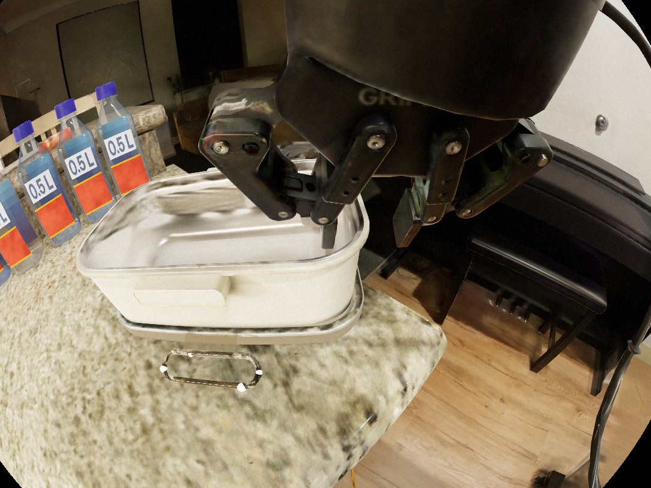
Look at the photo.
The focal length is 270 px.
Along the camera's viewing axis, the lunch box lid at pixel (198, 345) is 5.5 inches out.
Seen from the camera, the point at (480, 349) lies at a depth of 38.6 inches.
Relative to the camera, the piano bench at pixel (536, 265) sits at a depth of 26.6 inches.
